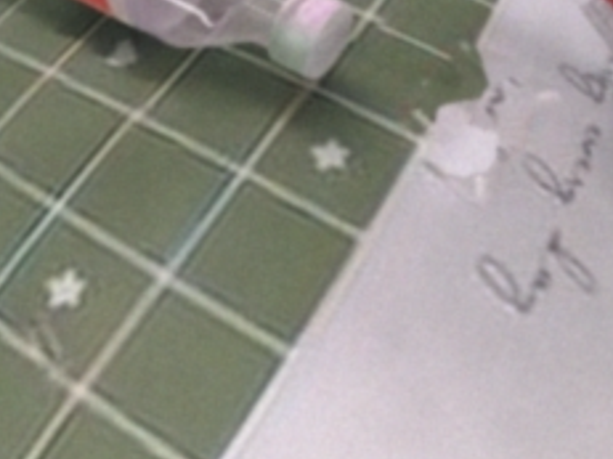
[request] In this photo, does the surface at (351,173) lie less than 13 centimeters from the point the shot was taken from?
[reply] No
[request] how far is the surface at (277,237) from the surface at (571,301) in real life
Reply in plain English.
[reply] Between the surface at (571,301) and the surface at (277,237), the distance is 10.8 centimeters.
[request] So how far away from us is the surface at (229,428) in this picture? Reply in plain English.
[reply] From the viewpoint of this photo, the surface at (229,428) is 17.0 centimeters away.
